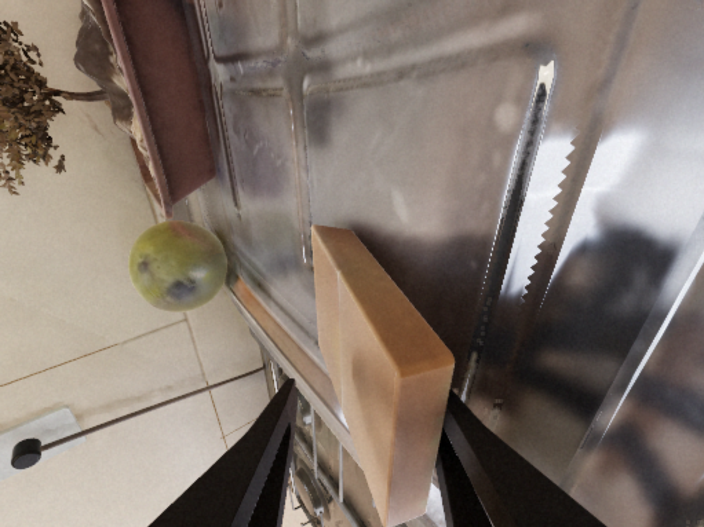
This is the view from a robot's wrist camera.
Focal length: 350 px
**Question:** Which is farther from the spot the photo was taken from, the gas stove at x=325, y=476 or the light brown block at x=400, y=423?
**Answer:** The gas stove is more distant.

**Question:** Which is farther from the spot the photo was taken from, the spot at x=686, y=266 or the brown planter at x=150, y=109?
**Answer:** The brown planter at x=150, y=109 is more distant.

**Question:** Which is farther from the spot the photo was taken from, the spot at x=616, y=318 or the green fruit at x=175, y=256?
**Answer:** The green fruit at x=175, y=256 is more distant.

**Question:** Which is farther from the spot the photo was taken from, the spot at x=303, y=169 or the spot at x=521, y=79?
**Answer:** The spot at x=303, y=169 is more distant.

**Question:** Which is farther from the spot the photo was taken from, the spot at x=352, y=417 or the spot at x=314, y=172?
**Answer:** The spot at x=314, y=172 is more distant.

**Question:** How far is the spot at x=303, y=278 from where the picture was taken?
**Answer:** Roughly 237 mm.

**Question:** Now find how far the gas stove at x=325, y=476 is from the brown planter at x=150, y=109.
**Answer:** I'd say 505 mm.

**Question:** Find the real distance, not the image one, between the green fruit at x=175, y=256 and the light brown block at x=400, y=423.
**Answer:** I'd say 318 mm.

